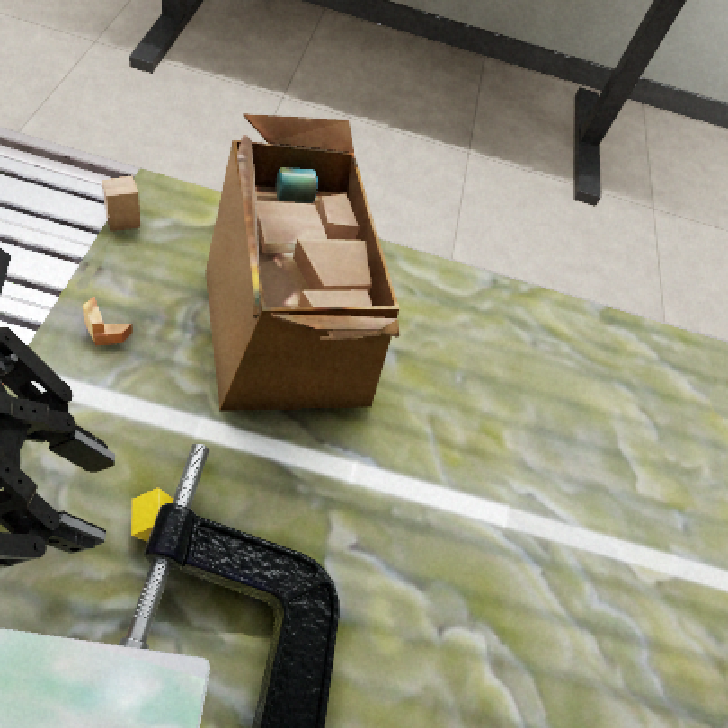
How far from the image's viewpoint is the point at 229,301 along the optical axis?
0.50m

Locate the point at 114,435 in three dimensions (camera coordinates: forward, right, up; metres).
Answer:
(0.482, -0.186, -0.054)

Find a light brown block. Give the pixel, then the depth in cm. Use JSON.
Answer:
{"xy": [128, 218], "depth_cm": 59.8}

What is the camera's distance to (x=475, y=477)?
535mm

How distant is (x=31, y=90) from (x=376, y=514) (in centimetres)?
188.3

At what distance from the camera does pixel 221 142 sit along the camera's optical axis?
1917 millimetres

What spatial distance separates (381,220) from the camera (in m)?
1.87

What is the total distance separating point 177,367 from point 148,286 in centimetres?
9.0

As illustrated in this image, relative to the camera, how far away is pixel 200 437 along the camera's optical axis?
49.8cm

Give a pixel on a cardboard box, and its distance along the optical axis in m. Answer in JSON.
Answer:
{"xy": [281, 376], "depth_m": 0.484}

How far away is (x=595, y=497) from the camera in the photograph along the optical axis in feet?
1.81

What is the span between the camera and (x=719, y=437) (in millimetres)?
623

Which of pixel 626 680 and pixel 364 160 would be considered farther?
pixel 364 160

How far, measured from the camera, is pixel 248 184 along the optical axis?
0.47 meters

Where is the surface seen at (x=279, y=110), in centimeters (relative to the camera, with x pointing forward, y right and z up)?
(207.0, -26.2, 76.2)

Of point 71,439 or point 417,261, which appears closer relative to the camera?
point 71,439

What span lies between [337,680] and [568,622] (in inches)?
6.94

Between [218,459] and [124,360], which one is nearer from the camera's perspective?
[218,459]

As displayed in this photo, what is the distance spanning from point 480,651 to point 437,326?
0.29 m
